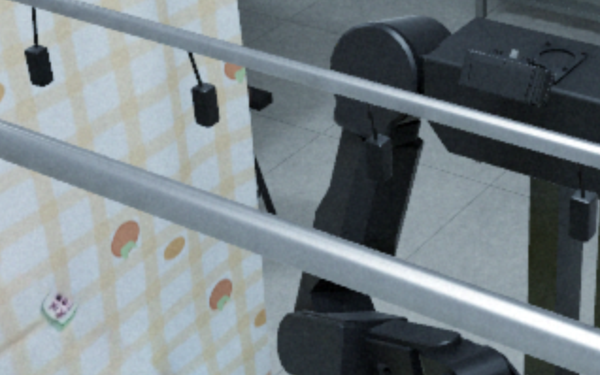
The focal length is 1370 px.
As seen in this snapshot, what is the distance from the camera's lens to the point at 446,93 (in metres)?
1.490

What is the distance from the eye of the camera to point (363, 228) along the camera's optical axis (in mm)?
1612

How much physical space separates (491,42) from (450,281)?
95.4 centimetres

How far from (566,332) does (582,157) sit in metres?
0.153

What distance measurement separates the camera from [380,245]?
164.0 cm

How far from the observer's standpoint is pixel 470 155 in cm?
151.0

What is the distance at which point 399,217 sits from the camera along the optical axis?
162.4 centimetres

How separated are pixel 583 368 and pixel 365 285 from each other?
0.107m

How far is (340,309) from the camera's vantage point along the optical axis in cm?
169.5

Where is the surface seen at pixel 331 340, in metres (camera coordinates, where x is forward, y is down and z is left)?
(1.603, 0.179, -0.037)

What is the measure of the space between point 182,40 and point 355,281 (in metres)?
0.270

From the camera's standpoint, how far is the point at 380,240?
162.8 cm

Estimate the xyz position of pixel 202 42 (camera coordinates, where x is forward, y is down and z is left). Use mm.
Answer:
(810, -85, 57)

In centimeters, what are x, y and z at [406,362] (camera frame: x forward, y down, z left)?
(151.4, 19.5, -11.9)

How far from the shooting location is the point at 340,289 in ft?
5.601

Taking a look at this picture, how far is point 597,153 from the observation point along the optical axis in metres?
0.669
